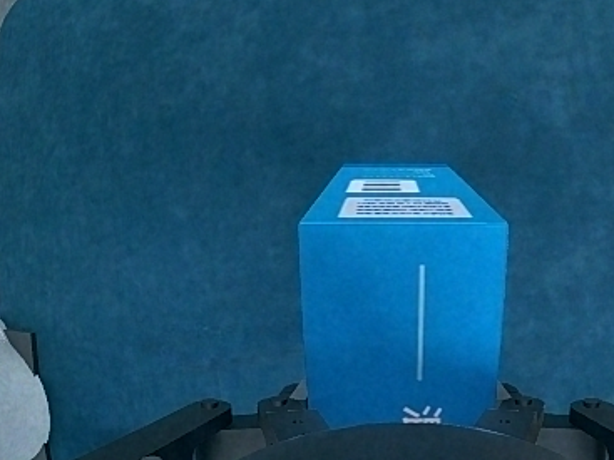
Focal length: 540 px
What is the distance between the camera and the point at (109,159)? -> I'd say 50.4 cm.
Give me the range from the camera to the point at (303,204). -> Depth: 45.3 cm.
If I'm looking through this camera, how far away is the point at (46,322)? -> Roughly 52.4 cm.
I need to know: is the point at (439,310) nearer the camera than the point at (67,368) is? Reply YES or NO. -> YES.
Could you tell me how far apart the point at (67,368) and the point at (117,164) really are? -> approx 21.6 cm
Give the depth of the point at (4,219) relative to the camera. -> Somewhere near 54.2 cm.
